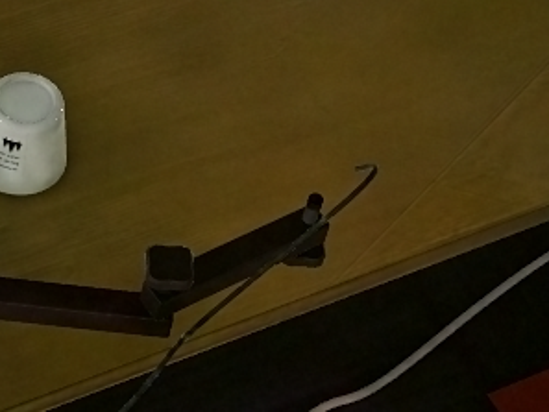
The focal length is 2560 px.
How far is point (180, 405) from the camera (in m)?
3.24
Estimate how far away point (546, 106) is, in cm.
264.6
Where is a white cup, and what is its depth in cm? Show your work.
Pixel: (28, 113)
Opposite edges: (12, 74), (12, 193)
Size in the image = 193 − 74 = 119 px
Actual size ≈ 11.7 cm
Distance from the camera = focal length × actual size / size in the image = 2560 × 11.7 / 119 = 251.7 cm
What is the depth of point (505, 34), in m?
2.70
